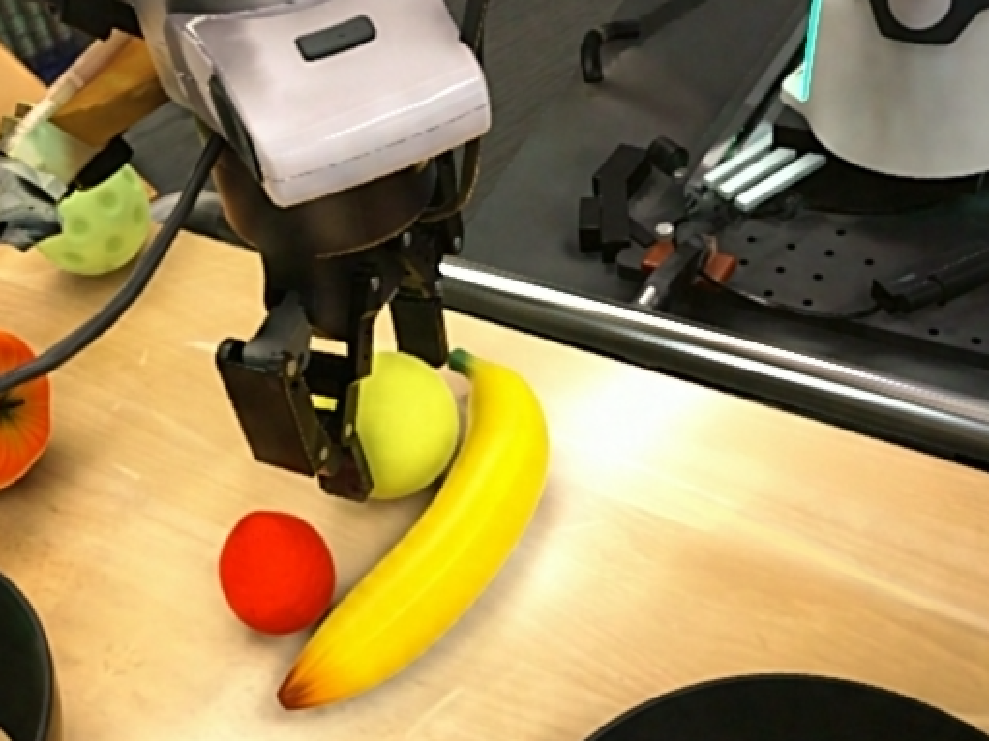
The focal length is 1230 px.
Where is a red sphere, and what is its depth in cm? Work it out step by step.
Position in the image: (269, 546)
Opposite edges: (277, 511), (277, 634)
Apparent span = 634 - 511 = 123 px
Physical span: about 4.7 cm
Depth = focal length * physical span / apparent span = 1230 * 4.7 / 123 = 47.0 cm
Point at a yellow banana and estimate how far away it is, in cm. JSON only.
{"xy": [475, 500], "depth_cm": 46.9}
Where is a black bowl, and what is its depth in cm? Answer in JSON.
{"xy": [779, 738], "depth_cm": 37.9}
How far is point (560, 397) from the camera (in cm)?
54.9
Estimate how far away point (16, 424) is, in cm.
53.5
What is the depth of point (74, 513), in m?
0.542
